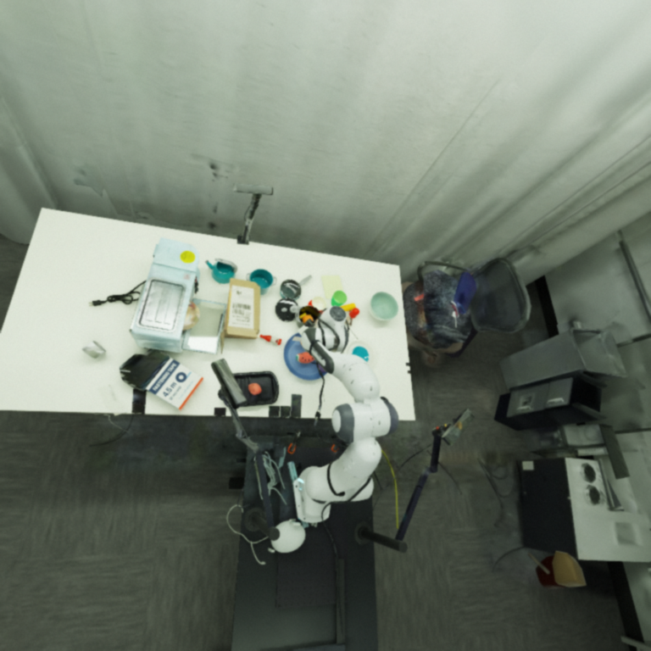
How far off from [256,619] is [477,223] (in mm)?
2294

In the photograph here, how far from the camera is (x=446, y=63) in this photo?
4.477ft

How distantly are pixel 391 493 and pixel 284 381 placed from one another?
1.313 meters

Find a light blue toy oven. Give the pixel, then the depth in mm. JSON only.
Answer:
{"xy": [169, 256], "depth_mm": 1574}

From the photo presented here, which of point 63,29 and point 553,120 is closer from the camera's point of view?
point 63,29

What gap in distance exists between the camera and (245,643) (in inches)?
54.44

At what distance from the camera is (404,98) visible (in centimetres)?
149.3

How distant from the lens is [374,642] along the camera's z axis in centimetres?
151.4

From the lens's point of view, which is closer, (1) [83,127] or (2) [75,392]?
(2) [75,392]

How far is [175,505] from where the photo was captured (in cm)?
209.0

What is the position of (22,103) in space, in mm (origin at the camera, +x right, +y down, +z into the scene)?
(-1218, -891, 1479)

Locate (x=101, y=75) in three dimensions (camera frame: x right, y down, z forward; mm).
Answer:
(-836, -931, 1372)

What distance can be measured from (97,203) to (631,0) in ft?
7.938

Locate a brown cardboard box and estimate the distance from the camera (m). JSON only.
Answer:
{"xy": [239, 291], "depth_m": 1.714}

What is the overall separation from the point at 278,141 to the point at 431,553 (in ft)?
8.624

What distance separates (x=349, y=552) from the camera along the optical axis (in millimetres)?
1609

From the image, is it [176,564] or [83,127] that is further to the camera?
[176,564]

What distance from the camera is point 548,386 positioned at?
262.3 centimetres

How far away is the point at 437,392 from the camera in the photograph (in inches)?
113.98
